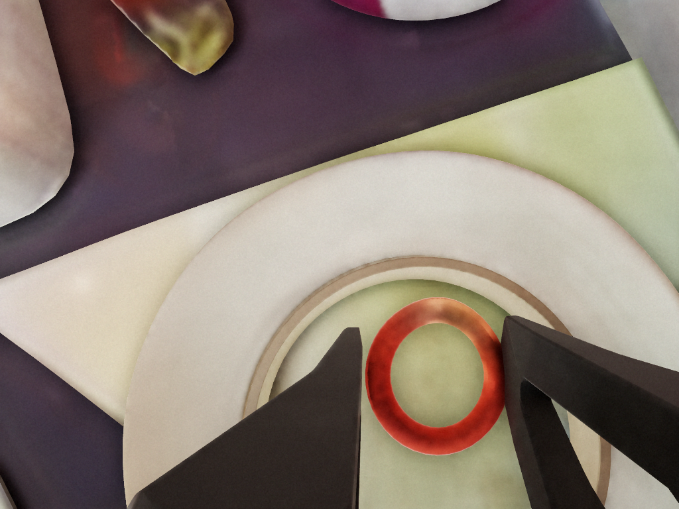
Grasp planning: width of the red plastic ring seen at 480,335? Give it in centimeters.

about 2.9 centimeters

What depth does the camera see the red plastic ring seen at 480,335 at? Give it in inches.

about 4.7 inches

